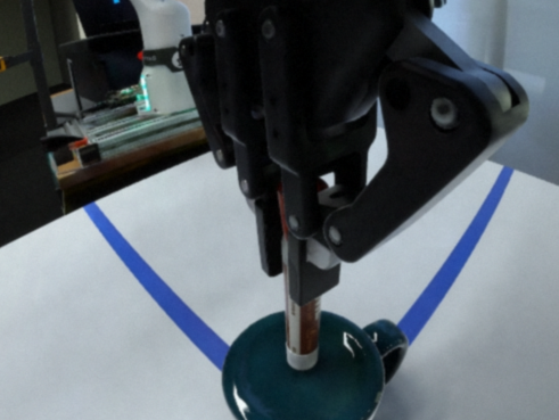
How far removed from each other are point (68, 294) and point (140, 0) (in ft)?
1.856

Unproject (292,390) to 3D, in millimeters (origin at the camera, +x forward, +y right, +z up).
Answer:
(175, 7, -101)

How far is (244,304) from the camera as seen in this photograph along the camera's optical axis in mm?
349

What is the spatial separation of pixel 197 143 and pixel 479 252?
0.597 m

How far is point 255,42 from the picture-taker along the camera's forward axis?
9.1 centimetres

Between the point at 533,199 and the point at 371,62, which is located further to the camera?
the point at 533,199

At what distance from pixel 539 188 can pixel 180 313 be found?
0.627 metres

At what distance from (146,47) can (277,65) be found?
69.4 cm

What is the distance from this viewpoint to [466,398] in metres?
0.235

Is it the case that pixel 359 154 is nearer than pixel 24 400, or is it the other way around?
pixel 359 154

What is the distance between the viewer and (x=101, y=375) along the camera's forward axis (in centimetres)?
27.0

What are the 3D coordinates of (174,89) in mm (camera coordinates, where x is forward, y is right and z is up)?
(668, -218, 251)

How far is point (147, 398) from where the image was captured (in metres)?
0.253

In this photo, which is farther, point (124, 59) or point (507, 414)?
point (124, 59)

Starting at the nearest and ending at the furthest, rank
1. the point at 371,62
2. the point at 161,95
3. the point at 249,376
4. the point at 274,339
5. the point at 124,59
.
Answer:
the point at 371,62
the point at 249,376
the point at 274,339
the point at 161,95
the point at 124,59

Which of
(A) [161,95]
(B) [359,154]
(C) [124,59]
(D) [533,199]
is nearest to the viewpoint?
(B) [359,154]

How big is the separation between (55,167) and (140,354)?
0.469 meters

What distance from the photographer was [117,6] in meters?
0.927

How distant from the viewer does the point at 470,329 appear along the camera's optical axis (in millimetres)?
296

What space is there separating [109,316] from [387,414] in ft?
0.955

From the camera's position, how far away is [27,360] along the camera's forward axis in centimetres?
27.2

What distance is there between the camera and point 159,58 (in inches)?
24.75

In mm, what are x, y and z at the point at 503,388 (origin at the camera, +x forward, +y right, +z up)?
(234, 200, -160)
